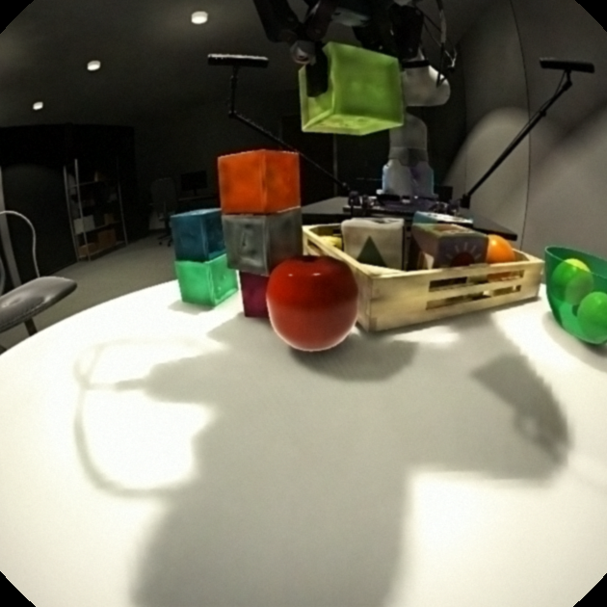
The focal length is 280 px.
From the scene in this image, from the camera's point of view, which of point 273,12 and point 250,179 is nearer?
point 273,12

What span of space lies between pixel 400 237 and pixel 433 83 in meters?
0.60

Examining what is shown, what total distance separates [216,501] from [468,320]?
0.28 metres

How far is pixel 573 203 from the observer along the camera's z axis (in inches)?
35.61

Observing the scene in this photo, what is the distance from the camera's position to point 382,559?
0.08m

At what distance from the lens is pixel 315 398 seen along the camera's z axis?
18.0cm

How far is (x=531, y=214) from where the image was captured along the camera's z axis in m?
1.34

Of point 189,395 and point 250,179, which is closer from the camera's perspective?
point 189,395

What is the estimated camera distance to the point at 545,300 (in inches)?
11.93

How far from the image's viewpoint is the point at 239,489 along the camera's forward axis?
0.12 metres

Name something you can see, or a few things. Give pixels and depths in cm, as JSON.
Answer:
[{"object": "swivel chair", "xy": [26, 305], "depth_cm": 69.5}, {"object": "round red fruit", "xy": [297, 293], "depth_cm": 19.2}, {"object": "orange block", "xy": [271, 171], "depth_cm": 21.6}, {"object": "light green block", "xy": [372, 80], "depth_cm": 13.8}]

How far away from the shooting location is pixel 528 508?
8.2 centimetres

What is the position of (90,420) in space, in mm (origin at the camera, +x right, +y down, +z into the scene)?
(-152, 84, 147)

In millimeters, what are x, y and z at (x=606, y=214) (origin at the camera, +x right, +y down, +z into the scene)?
(1367, -401, 674)

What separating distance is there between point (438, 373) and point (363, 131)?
0.20 m

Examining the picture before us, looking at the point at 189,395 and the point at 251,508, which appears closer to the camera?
the point at 251,508

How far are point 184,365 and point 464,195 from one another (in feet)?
4.06

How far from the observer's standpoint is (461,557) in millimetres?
72
